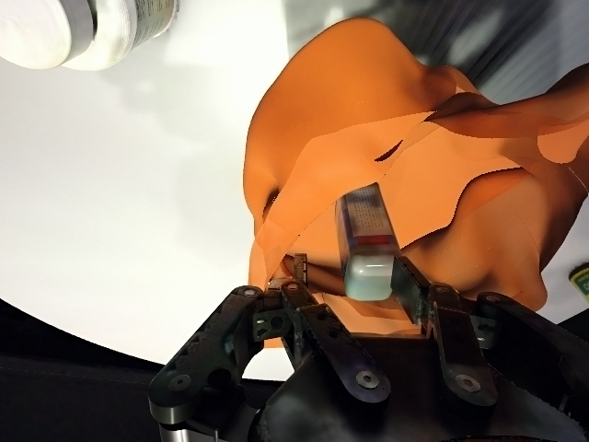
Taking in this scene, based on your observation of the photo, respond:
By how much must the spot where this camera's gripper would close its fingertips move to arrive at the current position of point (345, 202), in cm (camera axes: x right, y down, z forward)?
(1.0, -4.5, 6.5)

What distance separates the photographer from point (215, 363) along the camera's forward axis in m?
0.080

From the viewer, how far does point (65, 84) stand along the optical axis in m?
0.204

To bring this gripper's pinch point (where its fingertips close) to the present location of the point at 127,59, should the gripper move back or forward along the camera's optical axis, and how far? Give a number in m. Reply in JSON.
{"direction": "forward", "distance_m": 0.020}

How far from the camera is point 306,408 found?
7.0 centimetres

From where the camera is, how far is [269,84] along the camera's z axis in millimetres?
202

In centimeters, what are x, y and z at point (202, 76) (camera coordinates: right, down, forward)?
(-6.5, -10.3, 19.9)

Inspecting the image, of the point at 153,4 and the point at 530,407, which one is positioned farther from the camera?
the point at 153,4

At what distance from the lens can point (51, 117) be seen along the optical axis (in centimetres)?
22.2

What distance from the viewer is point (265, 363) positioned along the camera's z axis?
0.614 m

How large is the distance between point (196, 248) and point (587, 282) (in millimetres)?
466

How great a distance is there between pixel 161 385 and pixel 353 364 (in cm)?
5.1

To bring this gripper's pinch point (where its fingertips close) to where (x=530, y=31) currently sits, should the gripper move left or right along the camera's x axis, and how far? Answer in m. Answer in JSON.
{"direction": "right", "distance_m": 0.116}

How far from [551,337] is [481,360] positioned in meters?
0.038

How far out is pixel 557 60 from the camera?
18.7cm

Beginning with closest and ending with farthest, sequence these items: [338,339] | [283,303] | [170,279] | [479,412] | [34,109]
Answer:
1. [479,412]
2. [338,339]
3. [283,303]
4. [34,109]
5. [170,279]

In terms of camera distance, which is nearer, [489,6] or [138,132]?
[489,6]

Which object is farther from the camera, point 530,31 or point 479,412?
point 530,31

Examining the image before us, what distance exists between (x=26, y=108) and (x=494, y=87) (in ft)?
1.159

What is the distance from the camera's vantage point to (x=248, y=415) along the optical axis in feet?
0.244

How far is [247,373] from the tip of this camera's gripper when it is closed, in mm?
613

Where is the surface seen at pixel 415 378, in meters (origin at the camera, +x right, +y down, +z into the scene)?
(0.034, 0.045, 0.079)

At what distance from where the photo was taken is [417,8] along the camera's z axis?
16.9cm

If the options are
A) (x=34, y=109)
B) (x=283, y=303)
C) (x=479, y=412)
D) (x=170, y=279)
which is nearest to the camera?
(x=479, y=412)

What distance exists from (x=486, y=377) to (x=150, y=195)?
0.951ft

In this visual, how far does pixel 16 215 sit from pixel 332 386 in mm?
389

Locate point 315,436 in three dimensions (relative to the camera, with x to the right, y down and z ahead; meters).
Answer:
(0.005, 0.049, 0.063)
